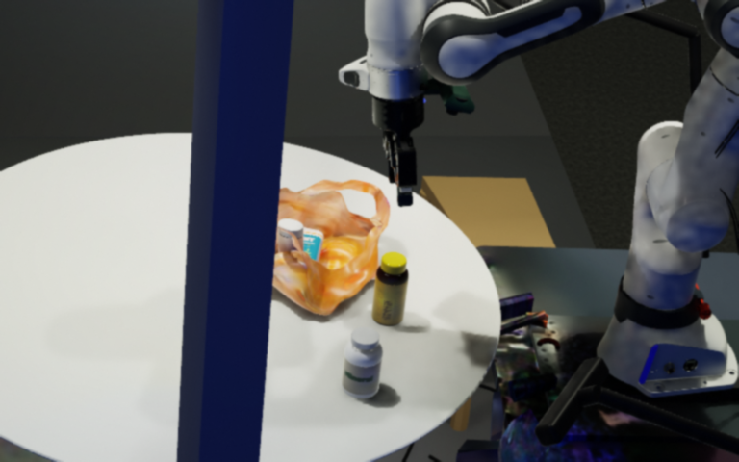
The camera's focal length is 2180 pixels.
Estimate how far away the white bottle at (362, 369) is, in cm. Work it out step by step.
True size ≈ 5.6 cm
Endpoints: (342, 367), (381, 371)
Size in the image = √((381 - 342)² + (371 - 367)²) = 39 px
Depth = focal length · true size / size in the image = 2180 · 5.6 / 39 = 313.0 cm
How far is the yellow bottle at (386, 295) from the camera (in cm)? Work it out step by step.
True size ≈ 5.0 cm
Endpoints: (373, 294), (405, 298)
Size in the image = √((405 - 373)² + (298 - 294)²) = 32 px
Depth = focal length · true size / size in the image = 2180 · 5.0 / 32 = 340.6 cm
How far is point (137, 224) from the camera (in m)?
3.514
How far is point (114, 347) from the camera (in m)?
3.244
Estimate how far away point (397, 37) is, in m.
3.069
